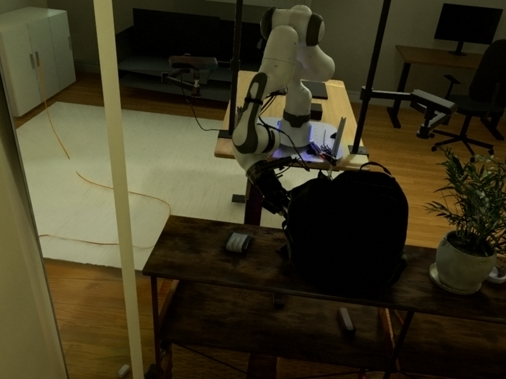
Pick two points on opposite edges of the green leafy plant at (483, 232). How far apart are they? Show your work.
Actual size: about 41.4 cm
Opposite edges: (478, 284), (491, 156)
Size in the image = sqrt((491 - 478)^2 + (284 - 156)^2) = 129 px
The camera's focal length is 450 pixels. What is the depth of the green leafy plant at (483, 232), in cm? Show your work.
Distance = focal length * actual size / size in the image = 450 * 41.4 / 129 = 144.4 cm
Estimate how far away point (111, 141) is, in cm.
110.7
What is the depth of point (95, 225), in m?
2.95
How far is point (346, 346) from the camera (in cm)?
168.5
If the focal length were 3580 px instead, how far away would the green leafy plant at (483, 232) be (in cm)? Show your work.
Distance = focal length * actual size / size in the image = 3580 * 41.4 / 129 = 1148.9 cm
